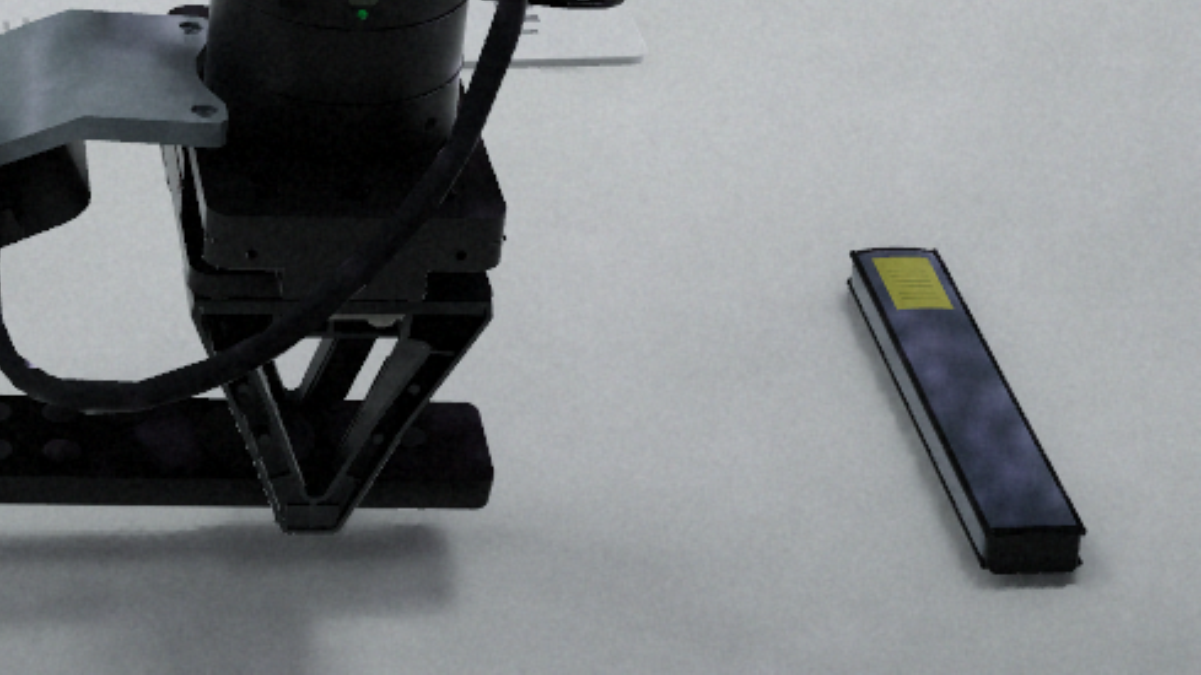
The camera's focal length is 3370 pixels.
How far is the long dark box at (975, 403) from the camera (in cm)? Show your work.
Physical size ≈ 2.7 cm
Edges: (918, 432), (1009, 387)
Apparent size = √((1009 - 918)² + (432 - 387)²) = 102 px
Depth = focal length × physical size / apparent size = 3370 × 2.7 / 102 = 89.2 cm
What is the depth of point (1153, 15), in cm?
110.0
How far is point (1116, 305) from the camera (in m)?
0.925
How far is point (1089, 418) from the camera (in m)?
0.871
